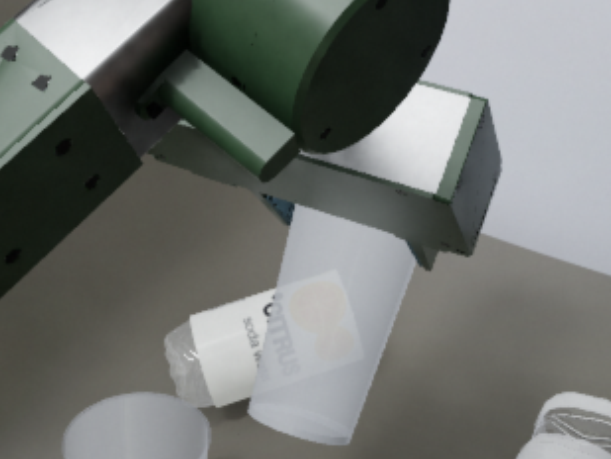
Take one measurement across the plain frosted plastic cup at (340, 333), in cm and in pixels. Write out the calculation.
Real size ≈ 6.0 cm
Endpoints: (271, 312), (385, 348)
Size in pixels = sqrt((385 - 271)^2 + (348 - 312)^2) = 120 px
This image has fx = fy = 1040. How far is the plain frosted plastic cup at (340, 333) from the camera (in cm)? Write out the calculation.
Distance from the camera = focal length * real size / size in pixels = 1040 * 6.0 / 120 = 52.0 cm
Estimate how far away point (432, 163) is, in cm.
37.3
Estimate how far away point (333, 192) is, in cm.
41.2
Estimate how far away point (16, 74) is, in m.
0.231
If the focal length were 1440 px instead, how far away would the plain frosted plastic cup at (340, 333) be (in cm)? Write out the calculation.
Distance from the camera = focal length * real size / size in pixels = 1440 * 6.0 / 120 = 72.0 cm
